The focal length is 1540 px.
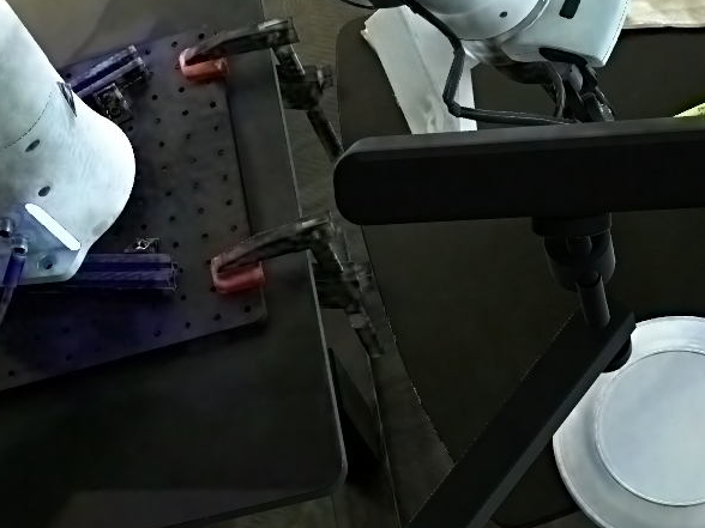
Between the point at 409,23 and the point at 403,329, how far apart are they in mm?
292

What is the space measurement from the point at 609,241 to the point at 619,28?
0.449 meters

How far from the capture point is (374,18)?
112.0 centimetres

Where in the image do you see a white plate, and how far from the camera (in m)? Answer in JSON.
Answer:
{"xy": [645, 443], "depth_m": 1.179}

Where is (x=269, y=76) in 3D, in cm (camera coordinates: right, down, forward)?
(-7.3, -16.5, 134.1)

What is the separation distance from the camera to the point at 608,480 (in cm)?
117.4

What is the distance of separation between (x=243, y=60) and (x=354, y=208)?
0.798m

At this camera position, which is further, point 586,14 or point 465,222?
point 465,222

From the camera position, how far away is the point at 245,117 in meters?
1.326

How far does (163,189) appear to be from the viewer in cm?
129.6

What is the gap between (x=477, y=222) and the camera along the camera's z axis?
130.8 cm

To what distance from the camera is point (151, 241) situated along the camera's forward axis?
127.2cm

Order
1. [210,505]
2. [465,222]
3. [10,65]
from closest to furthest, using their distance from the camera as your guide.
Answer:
[10,65], [210,505], [465,222]

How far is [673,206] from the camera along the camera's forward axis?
22.05 inches

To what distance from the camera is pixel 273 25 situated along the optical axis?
130.9 centimetres

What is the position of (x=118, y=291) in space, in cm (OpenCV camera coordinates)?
(-19.2, 2.3, 125.4)
